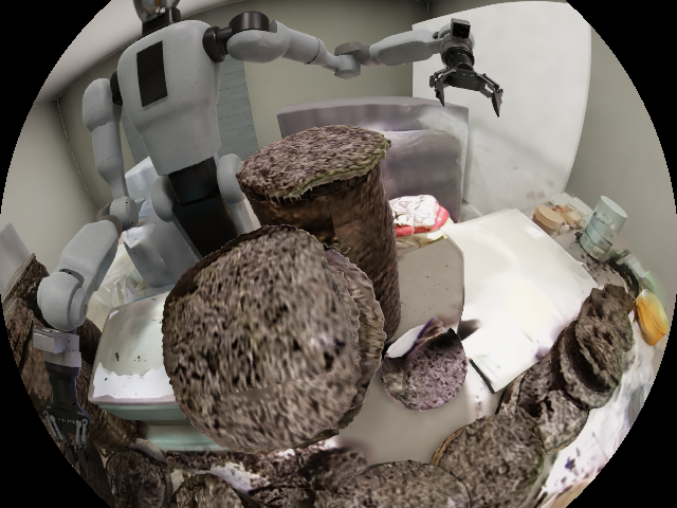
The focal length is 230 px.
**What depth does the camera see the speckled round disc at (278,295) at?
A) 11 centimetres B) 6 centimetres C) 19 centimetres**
C) 19 centimetres

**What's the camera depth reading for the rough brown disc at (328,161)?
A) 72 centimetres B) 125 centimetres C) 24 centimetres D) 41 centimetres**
C) 24 centimetres

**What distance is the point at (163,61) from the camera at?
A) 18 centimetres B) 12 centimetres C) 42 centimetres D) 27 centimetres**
D) 27 centimetres

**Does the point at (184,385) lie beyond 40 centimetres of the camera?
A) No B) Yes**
A) No

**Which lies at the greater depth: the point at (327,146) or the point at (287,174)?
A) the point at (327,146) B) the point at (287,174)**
A) the point at (327,146)

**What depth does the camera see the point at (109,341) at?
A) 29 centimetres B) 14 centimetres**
A) 29 centimetres

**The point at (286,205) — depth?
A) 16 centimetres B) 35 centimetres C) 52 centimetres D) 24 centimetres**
D) 24 centimetres

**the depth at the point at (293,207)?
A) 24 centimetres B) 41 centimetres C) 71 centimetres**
A) 24 centimetres

